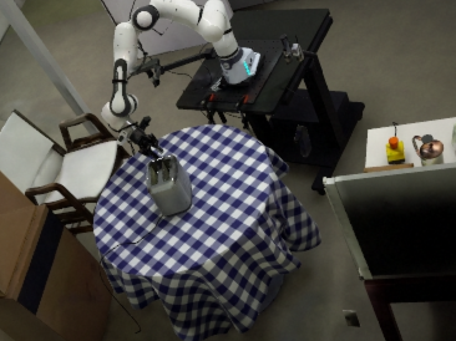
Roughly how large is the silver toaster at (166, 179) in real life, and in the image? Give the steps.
Real size ~ 27.0 cm
Endpoints: (159, 158), (178, 213)
Apparent size = sqrt((178 - 159)**2 + (213 - 158)**2) = 58 px
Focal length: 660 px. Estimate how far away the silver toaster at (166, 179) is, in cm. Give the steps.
Distance = focal length * real size / apparent size = 660 * 27.0 / 58 = 307.2 cm
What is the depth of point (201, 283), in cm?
296.4
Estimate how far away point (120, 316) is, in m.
3.813
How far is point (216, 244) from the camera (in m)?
2.852
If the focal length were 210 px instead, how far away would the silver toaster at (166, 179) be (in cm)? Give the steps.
Distance = focal length * real size / apparent size = 210 * 27.0 / 58 = 97.8 cm
